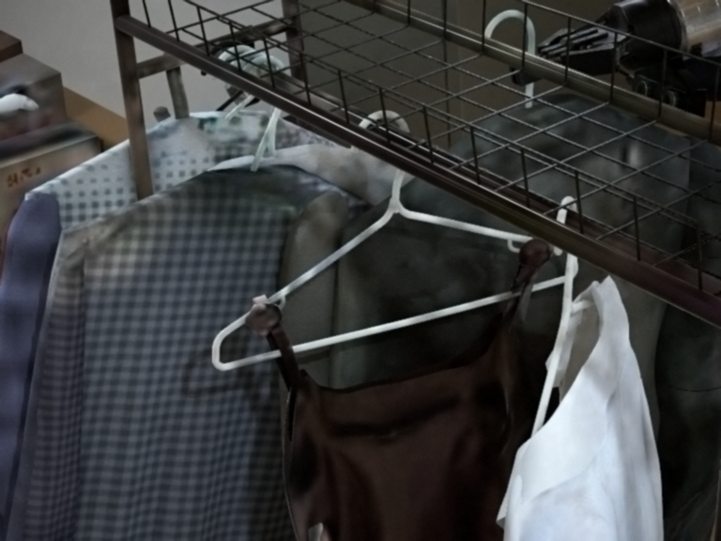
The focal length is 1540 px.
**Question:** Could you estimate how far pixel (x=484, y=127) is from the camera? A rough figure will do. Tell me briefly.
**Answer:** The distance from the camera to pixel (x=484, y=127) is 1.6 meters.

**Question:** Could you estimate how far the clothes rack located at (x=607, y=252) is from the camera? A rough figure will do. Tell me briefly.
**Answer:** The distance from the camera to the clothes rack located at (x=607, y=252) is 1.1 meters.

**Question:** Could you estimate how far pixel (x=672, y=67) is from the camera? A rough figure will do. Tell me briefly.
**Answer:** The distance from the camera to pixel (x=672, y=67) is 1.7 meters.

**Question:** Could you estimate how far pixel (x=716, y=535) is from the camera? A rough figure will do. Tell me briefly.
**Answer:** The distance from the camera to pixel (x=716, y=535) is 1.1 meters.

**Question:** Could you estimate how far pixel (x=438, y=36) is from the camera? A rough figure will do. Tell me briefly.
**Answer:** The distance from the camera to pixel (x=438, y=36) is 1.5 meters.

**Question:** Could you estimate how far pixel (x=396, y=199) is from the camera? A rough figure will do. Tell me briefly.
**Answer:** The distance from the camera to pixel (x=396, y=199) is 1.5 meters.

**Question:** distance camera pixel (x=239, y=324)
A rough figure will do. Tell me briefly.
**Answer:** Pixel (x=239, y=324) appears at a camera distance of 1.5 meters.

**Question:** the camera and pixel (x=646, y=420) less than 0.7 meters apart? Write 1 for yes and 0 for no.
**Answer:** 0

